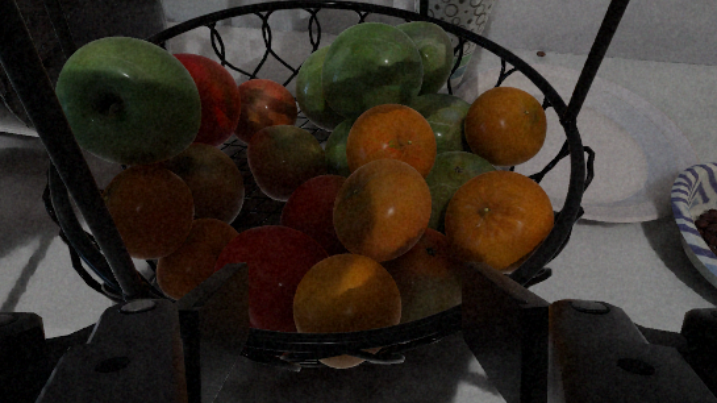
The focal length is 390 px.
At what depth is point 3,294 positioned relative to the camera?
261 millimetres

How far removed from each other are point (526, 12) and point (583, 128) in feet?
0.545

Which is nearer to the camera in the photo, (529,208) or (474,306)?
(474,306)

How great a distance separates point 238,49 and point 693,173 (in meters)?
0.471

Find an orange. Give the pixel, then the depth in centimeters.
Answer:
(388, 216), 17.9 centimeters

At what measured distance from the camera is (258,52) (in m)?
0.475

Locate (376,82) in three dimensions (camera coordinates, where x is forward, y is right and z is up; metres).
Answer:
(0.256, 0.012, 0.078)

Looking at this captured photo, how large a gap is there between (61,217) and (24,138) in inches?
10.31

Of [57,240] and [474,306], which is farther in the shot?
[57,240]

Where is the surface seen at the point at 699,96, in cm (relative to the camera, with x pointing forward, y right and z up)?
(46.1, 38.9, 12.0)

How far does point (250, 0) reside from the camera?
0.484 meters

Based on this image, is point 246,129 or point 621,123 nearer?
point 246,129

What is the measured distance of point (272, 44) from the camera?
0.488 meters

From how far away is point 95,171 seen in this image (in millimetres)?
336

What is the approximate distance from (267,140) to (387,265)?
129 millimetres

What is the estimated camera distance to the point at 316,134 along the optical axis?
383 mm

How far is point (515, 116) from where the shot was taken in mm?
243

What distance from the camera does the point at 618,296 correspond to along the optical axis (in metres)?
0.289
